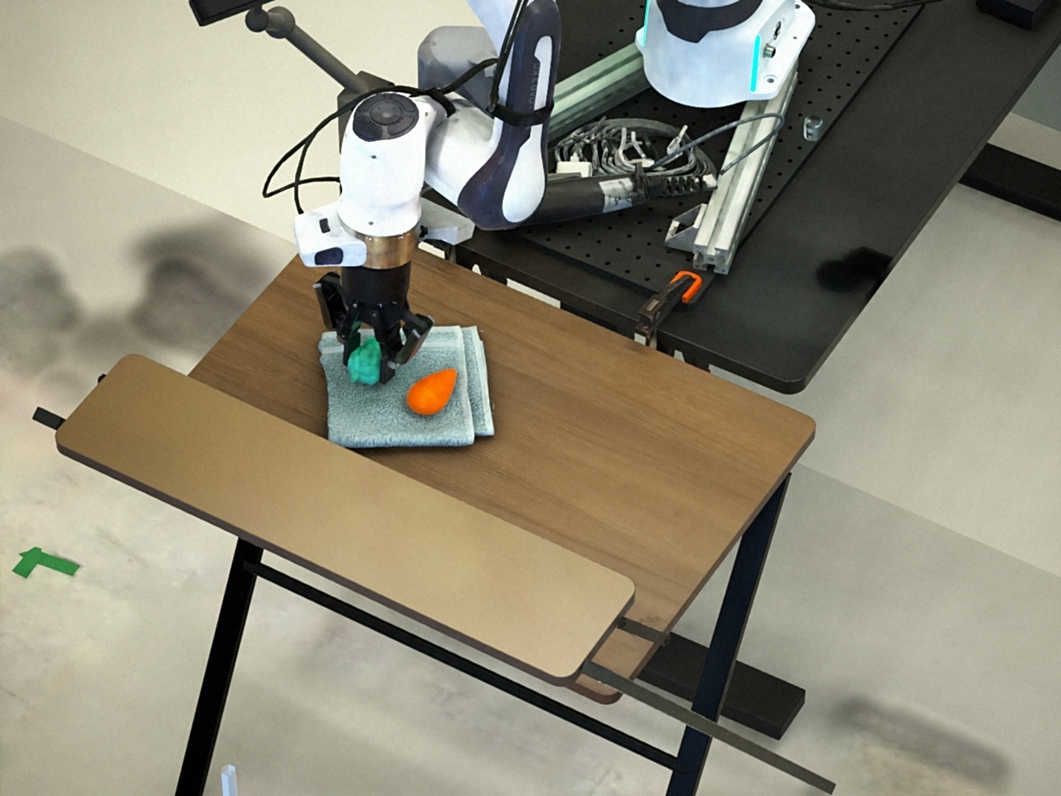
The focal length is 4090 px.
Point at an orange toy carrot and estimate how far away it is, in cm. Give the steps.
Position in the image: (435, 386)
Edge pixels: (408, 406), (455, 382)
Apparent size = √((455 - 408)² + (406 - 382)²) = 53 px
Real size ≈ 6.0 cm
Depth = focal length × real size / apparent size = 4090 × 6.0 / 53 = 463.0 cm
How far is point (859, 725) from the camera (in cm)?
506.0
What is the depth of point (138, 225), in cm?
564.9
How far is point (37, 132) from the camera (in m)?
5.775
